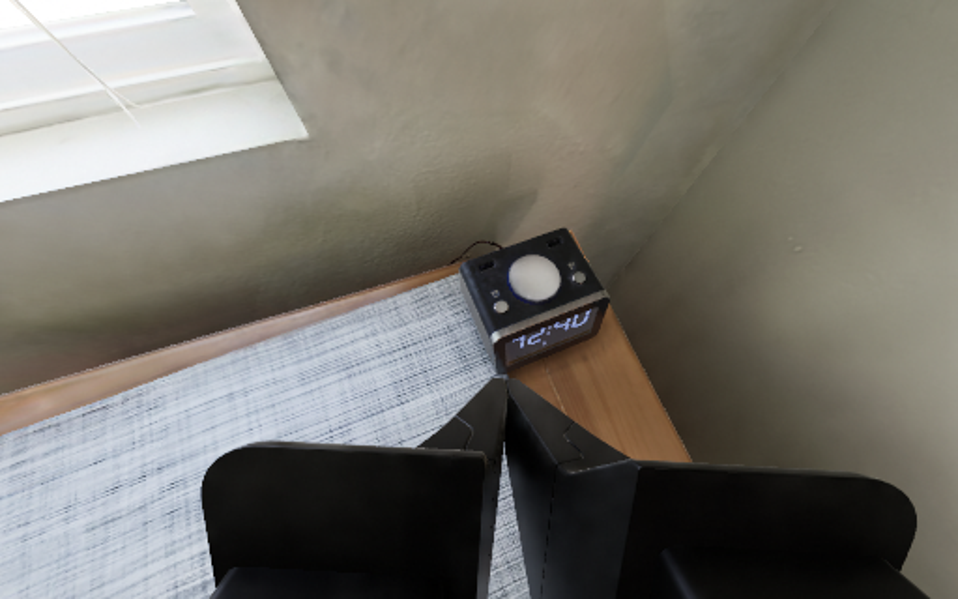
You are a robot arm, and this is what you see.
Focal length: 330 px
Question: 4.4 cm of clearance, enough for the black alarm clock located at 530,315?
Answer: no

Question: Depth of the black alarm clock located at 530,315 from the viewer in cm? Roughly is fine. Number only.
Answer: 24

